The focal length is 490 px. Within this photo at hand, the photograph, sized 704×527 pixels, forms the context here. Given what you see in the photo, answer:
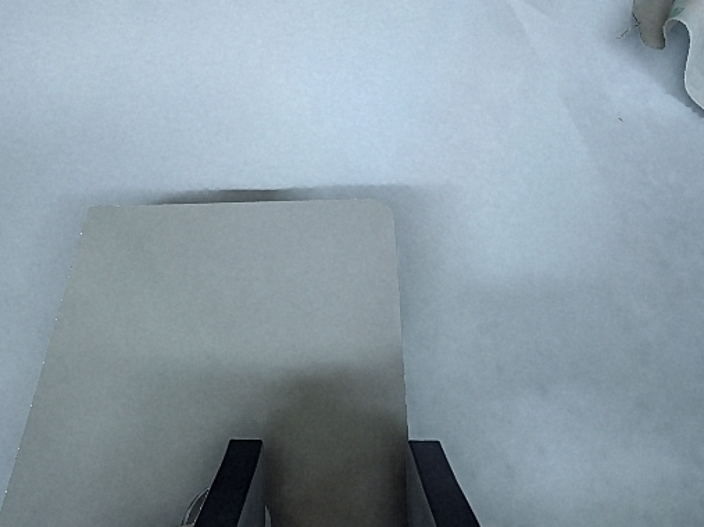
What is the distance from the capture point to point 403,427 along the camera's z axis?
11.6 centimetres

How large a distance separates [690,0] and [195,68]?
210 mm

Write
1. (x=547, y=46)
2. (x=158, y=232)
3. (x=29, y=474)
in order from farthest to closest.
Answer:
(x=547, y=46), (x=158, y=232), (x=29, y=474)

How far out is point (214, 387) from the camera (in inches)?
4.68

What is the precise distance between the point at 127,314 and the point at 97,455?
3.5 centimetres

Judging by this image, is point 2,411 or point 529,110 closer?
point 2,411

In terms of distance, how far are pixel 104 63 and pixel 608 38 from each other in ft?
0.749

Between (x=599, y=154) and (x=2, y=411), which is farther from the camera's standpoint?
(x=599, y=154)

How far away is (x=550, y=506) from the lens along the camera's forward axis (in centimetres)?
16.7

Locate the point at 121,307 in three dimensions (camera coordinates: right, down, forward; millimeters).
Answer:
(-61, 12, 128)

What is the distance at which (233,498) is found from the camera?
0.084 metres

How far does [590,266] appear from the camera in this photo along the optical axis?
0.197 metres

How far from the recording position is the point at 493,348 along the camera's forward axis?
182 mm

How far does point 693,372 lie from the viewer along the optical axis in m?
0.188

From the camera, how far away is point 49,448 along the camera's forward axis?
0.365ft

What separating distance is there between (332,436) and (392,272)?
0.046 metres

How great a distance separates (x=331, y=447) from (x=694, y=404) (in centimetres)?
14.7

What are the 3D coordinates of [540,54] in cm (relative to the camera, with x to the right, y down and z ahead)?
(8.6, -9.6, 22.9)

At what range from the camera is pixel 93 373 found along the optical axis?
12.0cm

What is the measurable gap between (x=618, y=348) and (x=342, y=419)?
0.406ft

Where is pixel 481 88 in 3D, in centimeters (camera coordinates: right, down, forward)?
(5.7, -7.8, 21.9)

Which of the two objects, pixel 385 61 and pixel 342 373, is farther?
pixel 385 61

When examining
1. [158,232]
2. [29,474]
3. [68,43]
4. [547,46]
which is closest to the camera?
[29,474]
